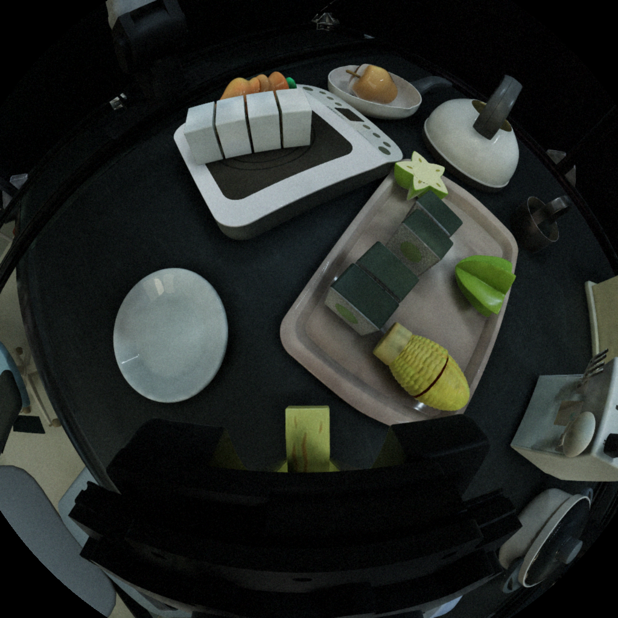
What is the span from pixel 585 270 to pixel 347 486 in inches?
17.49

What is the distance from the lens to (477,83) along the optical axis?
0.254 metres

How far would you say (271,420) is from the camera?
16.2 cm

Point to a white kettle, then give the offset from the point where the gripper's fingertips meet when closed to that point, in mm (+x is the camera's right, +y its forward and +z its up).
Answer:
(458, 130), offset (152, 44, 274)

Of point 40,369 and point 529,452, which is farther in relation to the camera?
point 40,369

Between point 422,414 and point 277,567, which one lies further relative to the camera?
point 422,414

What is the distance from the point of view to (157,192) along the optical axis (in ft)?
0.661

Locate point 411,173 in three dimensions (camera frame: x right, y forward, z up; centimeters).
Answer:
(8.5, 17.7, 11.1)

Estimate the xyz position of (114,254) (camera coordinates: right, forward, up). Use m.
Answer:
(-0.181, 0.185, 0.051)

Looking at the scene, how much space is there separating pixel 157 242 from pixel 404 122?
30.7cm

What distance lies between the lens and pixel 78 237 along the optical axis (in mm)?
189

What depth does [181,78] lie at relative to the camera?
0.205 m

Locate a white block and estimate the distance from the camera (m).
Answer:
[267, 126], 0.147 m

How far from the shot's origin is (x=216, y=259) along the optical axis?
0.187 m

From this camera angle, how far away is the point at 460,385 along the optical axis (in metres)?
0.135

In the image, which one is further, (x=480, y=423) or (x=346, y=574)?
(x=480, y=423)

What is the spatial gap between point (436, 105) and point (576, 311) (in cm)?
34.6

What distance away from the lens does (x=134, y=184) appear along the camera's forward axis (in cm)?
20.4

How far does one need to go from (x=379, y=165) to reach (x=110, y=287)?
0.828ft

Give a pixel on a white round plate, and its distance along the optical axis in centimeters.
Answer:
(160, 314), 17.2 centimeters
